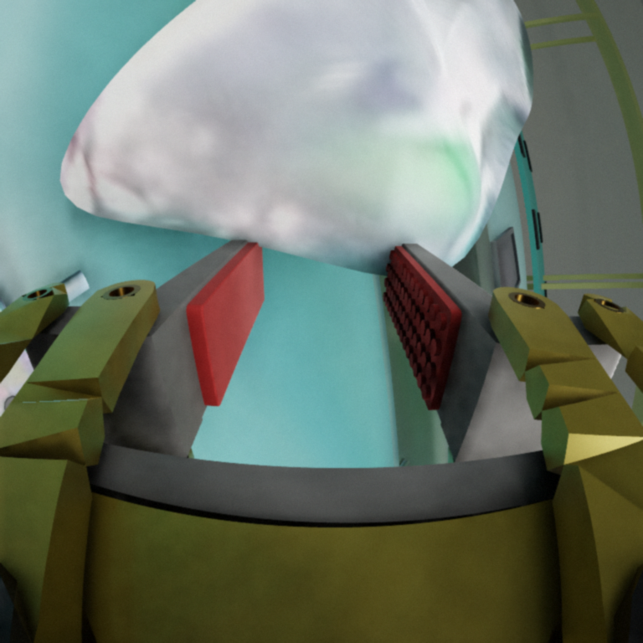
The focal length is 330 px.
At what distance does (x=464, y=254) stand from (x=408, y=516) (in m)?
0.109

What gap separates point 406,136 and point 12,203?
0.491ft

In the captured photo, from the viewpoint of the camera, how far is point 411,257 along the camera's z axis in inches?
3.26

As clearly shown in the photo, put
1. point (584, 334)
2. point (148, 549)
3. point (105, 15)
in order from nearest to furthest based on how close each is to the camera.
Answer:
point (148, 549) → point (584, 334) → point (105, 15)

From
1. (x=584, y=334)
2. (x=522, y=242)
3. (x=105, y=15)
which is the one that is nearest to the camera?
(x=584, y=334)

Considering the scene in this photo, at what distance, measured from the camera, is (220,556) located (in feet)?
0.051

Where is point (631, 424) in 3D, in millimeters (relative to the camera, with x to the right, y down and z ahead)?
(25, 8, 18)

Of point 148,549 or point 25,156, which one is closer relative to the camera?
point 148,549

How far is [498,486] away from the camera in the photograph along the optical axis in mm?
21

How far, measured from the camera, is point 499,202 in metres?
0.822

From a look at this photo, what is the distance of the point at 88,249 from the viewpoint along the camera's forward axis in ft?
0.384

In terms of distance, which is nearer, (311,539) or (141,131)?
(311,539)

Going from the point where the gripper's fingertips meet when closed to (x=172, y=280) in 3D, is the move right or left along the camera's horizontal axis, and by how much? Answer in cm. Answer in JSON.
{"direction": "left", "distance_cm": 3.0}

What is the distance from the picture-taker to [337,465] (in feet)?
0.820

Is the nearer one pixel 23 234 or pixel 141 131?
pixel 141 131

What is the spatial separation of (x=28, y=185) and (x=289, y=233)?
0.389ft

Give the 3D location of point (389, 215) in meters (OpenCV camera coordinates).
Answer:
(0.019, -0.029, 0.086)

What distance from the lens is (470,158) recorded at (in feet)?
0.279

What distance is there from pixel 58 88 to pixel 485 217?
0.198m

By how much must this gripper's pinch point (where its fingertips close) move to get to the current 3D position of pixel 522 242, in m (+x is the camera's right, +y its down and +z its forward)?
(0.874, -0.329, 1.127)

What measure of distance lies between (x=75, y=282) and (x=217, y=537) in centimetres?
13.1

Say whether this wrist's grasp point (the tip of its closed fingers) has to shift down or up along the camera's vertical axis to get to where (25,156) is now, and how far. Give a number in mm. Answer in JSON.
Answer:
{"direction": "up", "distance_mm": 55}

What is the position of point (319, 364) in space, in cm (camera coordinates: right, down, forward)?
(-0.1, 3.0, 23.2)

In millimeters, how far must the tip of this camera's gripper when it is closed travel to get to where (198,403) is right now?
63

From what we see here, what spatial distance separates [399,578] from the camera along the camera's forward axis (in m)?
0.015

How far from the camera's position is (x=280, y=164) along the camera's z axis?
0.235 feet

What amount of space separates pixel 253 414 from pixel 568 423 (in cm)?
18.5
